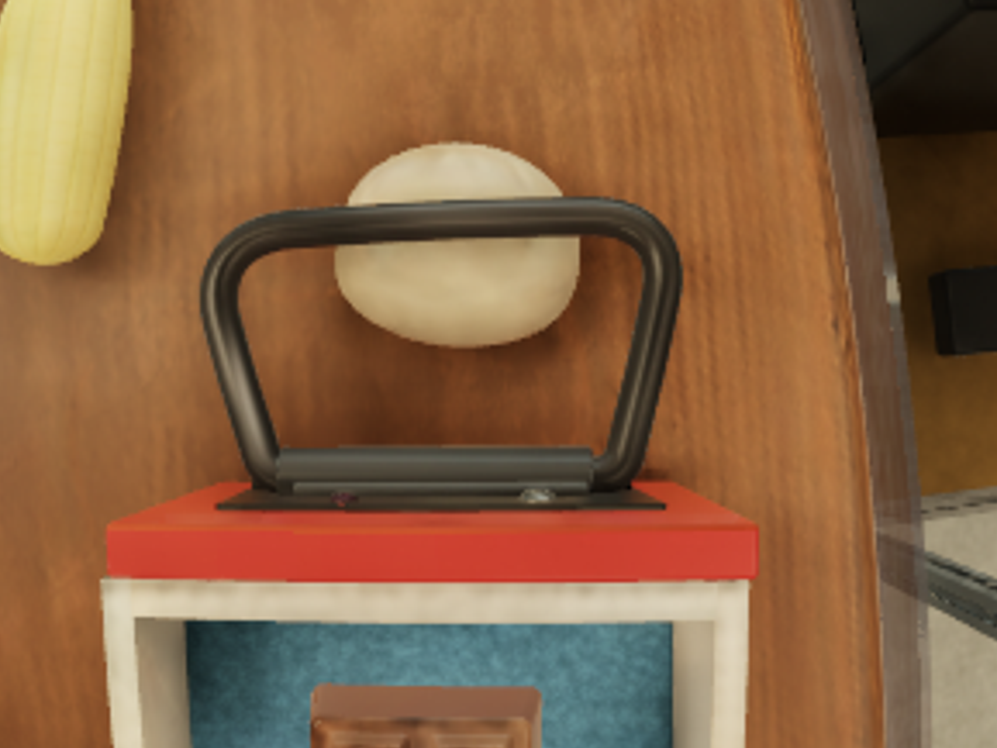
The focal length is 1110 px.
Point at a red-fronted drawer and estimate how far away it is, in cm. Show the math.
Pixel: (194, 563)
Edge pixels: (107, 548), (748, 591)
Size in pixels = sqrt((748 - 107)^2 + (591 - 548)^2) = 642 px
Physical size ≈ 11.0 cm
Depth = focal length * physical size / size in pixels = 1110 * 11.0 / 642 = 19.0 cm
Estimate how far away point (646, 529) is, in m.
0.181
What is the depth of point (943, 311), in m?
0.714
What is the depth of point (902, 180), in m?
0.745
